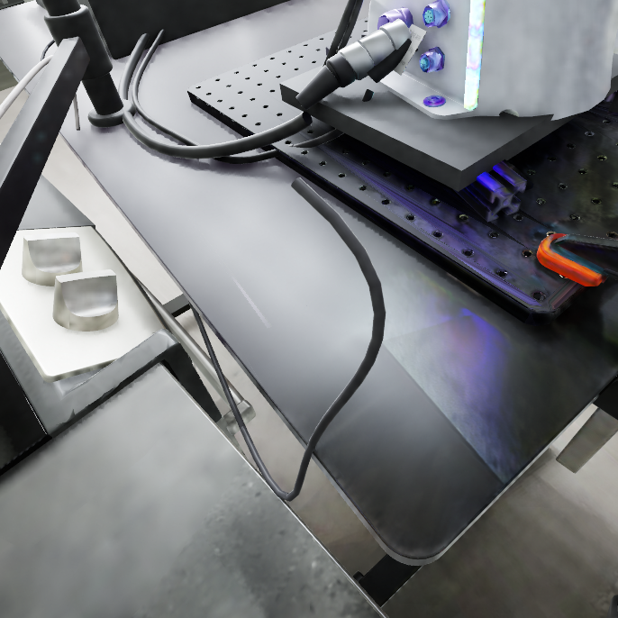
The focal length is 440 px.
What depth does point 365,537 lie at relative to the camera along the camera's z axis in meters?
1.012

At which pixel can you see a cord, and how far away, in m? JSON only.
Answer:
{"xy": [171, 133], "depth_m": 0.447}

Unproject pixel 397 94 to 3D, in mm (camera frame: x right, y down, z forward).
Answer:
(71, -172, 348)

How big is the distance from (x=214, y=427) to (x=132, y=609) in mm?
98

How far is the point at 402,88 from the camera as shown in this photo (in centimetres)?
35.0

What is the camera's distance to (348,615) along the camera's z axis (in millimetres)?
209

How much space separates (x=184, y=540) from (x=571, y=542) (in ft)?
3.396

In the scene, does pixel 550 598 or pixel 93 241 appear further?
pixel 550 598

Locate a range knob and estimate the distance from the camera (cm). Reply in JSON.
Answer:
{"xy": [66, 256], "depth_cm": 40.6}

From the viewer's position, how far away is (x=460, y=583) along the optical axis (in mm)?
932

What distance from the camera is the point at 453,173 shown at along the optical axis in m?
0.280

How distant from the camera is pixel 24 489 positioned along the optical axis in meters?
0.270

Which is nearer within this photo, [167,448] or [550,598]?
[167,448]

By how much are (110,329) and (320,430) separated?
0.242 metres

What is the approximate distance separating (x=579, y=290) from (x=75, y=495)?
1.042ft

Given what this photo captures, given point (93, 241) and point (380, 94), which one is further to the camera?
point (93, 241)

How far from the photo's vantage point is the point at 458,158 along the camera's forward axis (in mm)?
283

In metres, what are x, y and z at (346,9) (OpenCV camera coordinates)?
(0.028, -0.225, 0.327)

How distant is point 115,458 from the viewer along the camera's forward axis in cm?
27.6
